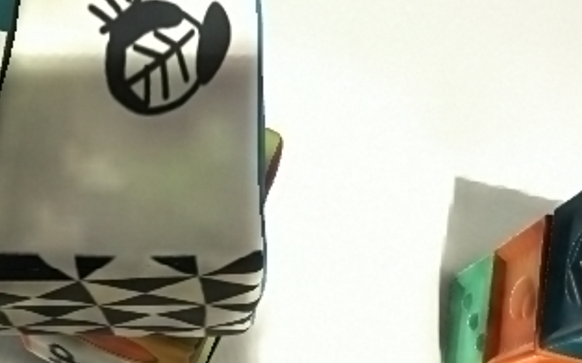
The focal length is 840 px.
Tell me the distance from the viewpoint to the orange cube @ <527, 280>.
Approximately 34.4 centimetres
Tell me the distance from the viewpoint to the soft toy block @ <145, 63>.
Approximately 18.7 centimetres
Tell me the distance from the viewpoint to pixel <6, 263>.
Approximately 17.0 centimetres
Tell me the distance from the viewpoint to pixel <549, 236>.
Approximately 32.9 centimetres
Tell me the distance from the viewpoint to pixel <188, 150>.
Approximately 18.0 centimetres
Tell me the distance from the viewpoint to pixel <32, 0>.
Approximately 19.2 centimetres
